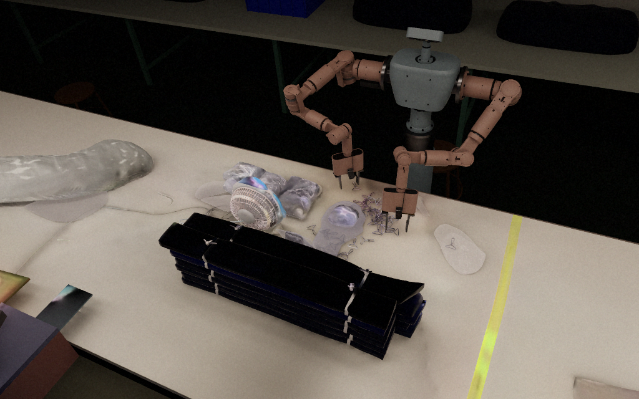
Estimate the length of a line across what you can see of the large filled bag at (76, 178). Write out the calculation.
Actual span ≈ 36.0 cm
Edges: (72, 152), (82, 218)
Span in pixels = √((82 − 72)² + (218 − 152)²) = 67 px
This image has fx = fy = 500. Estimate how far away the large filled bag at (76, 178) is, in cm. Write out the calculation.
Distance from the camera = focal length × actual span / span in pixels = 500 × 36.0 / 67 = 268.7 cm
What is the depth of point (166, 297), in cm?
208.8
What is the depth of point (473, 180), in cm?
359.6
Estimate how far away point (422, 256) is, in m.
2.147
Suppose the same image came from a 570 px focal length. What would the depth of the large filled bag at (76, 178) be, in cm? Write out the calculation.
Distance from the camera = focal length × actual span / span in pixels = 570 × 36.0 / 67 = 306.3 cm
